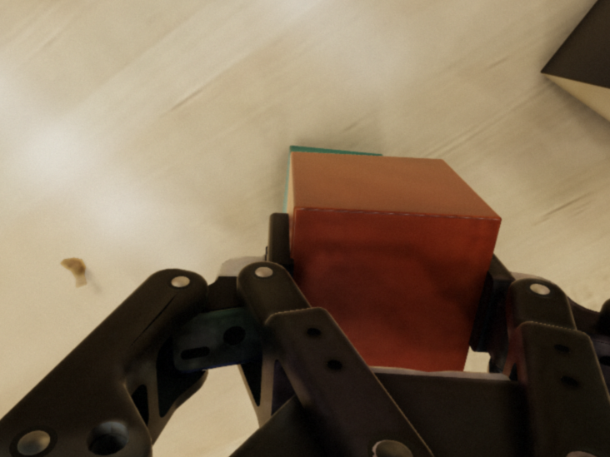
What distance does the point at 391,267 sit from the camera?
0.435ft

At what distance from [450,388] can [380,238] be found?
4.5 cm

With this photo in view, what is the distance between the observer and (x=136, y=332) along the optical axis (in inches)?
3.67

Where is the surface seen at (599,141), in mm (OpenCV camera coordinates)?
(134, -40, 252)

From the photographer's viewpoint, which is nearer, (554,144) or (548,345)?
(548,345)

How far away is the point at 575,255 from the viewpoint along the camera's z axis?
27.5cm

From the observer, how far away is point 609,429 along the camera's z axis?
0.08 meters

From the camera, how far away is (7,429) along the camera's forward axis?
0.229 ft

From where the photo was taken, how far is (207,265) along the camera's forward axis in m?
0.27

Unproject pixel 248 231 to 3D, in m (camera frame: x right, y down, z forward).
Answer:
(-0.029, 0.002, 0.263)

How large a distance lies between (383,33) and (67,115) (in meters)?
0.15

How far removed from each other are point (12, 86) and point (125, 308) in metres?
0.18

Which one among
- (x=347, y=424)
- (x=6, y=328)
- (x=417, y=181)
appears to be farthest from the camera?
(x=6, y=328)

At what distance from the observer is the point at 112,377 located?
8.2cm

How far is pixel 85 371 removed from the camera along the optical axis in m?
0.08

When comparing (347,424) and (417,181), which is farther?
(417,181)

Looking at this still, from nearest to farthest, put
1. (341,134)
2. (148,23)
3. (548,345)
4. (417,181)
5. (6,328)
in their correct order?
1. (548,345)
2. (417,181)
3. (148,23)
4. (341,134)
5. (6,328)

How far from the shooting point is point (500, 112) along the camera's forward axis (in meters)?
0.24

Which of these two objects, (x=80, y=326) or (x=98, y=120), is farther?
(x=80, y=326)

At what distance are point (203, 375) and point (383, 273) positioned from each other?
0.167ft

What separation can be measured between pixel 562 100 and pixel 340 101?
0.10m

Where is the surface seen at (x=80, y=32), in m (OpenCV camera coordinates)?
(-0.100, -0.087, 0.223)

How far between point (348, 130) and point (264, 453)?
0.622 ft
